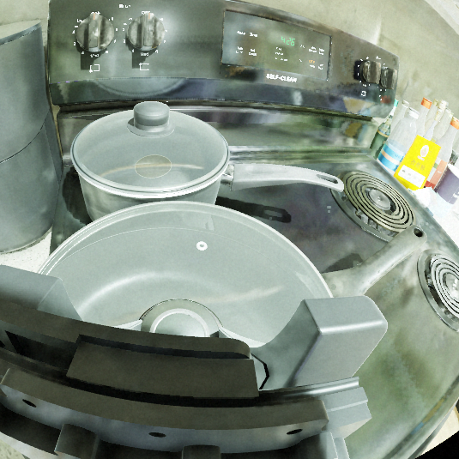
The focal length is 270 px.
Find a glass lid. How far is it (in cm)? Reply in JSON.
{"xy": [178, 143], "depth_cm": 28.5}
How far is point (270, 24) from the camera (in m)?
0.37
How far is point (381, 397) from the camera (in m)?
0.18
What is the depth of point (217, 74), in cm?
38.6
